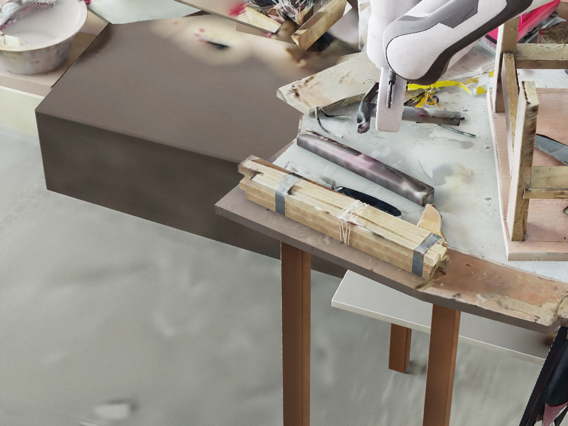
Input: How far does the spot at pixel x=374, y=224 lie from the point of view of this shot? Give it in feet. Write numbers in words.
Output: seven feet
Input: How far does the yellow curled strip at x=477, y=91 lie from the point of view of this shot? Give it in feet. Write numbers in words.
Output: eight feet
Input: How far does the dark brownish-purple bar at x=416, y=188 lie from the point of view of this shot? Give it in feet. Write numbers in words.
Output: seven feet
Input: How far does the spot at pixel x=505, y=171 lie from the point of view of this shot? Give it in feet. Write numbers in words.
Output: seven feet
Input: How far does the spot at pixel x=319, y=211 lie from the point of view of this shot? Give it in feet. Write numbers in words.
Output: seven feet
